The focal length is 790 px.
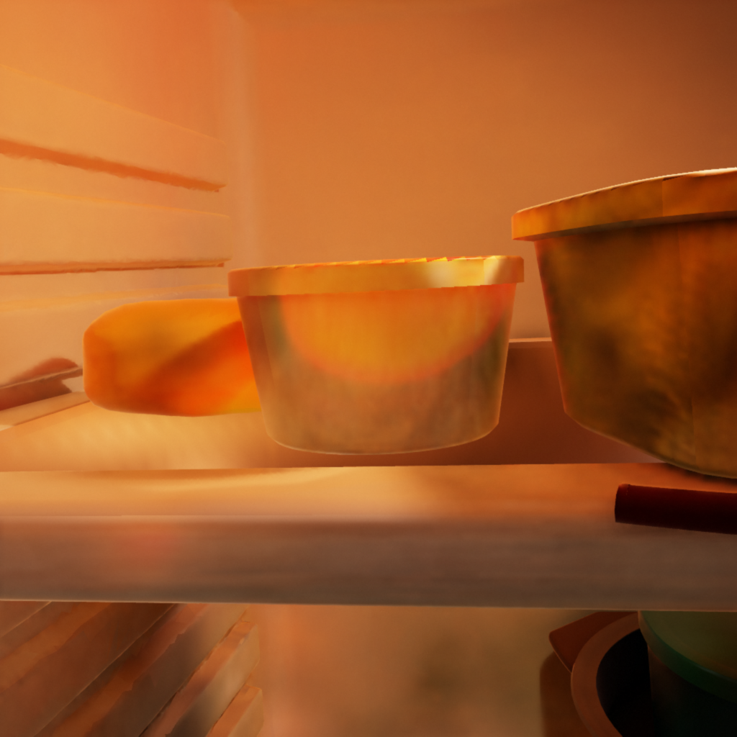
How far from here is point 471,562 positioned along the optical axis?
0.143m

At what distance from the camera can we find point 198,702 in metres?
0.434

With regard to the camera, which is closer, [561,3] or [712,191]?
[712,191]

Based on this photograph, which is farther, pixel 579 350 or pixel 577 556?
pixel 579 350

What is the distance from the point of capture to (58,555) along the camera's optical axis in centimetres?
15.6

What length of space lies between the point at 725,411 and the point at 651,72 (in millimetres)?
405

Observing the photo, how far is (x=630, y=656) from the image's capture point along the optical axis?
18.93 inches

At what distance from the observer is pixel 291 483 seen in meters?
0.165

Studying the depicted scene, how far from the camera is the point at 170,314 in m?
0.258

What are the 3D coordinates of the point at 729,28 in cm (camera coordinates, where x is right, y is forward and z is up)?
(21.7, 47.5, 20.5)

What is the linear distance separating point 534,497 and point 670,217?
55mm

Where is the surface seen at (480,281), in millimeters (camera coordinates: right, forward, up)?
(27, 189, 21)

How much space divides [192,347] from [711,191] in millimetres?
172

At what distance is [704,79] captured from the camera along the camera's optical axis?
0.480 metres

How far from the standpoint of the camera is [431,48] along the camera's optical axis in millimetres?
500

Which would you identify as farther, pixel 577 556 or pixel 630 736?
pixel 630 736

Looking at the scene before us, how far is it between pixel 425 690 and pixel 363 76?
1.370ft

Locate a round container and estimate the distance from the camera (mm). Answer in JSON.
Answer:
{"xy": [437, 322], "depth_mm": 188}
